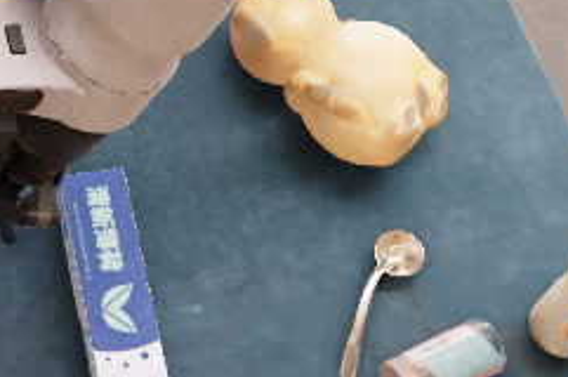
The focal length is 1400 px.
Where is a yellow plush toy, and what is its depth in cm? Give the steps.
Position in the image: (364, 64)
Edges: (291, 108), (376, 22)
Apparent size = √((376 - 291)² + (108 - 22)²) = 121 px
Real size ≈ 10.7 cm
Depth = focal length · real size / apparent size = 1400 · 10.7 / 121 = 123.8 cm
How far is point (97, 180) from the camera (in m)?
1.166
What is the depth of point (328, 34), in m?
1.226
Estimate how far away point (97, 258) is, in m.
1.135
